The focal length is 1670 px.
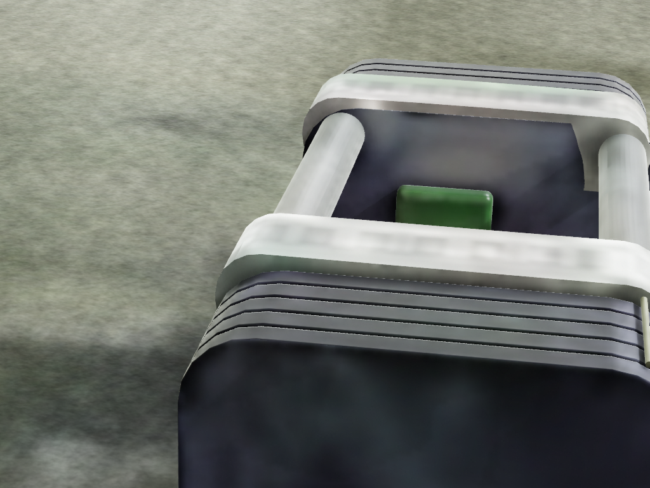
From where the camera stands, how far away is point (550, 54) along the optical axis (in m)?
1.386

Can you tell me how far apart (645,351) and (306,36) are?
0.993m

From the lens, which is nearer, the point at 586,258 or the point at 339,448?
the point at 339,448

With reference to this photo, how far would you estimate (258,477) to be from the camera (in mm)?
471

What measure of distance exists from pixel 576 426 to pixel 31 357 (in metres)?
0.427

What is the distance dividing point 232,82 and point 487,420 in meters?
0.856

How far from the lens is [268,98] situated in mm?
1246

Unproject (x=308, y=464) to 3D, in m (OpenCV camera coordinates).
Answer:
(-0.005, 0.062, 0.467)

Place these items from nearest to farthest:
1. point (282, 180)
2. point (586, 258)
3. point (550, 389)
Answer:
1. point (550, 389)
2. point (586, 258)
3. point (282, 180)

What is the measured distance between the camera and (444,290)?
0.491 metres

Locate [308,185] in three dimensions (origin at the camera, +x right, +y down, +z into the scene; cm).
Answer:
(-0.6, -2.0, 57.3)

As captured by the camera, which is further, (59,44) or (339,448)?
(59,44)

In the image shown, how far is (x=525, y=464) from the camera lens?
458 mm

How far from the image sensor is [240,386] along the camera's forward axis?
1.513 feet

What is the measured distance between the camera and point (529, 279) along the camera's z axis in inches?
19.38

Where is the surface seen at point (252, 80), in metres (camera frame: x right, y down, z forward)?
(-0.056, -0.126, 1.291)

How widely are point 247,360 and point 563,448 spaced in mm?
89

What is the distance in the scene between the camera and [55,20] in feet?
4.763

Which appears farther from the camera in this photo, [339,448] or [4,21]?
[4,21]

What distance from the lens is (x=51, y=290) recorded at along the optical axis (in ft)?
2.955

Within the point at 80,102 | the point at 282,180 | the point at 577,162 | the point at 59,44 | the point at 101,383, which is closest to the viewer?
the point at 577,162

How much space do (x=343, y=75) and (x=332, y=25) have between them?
78.0cm

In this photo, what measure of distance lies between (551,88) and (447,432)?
0.256 meters
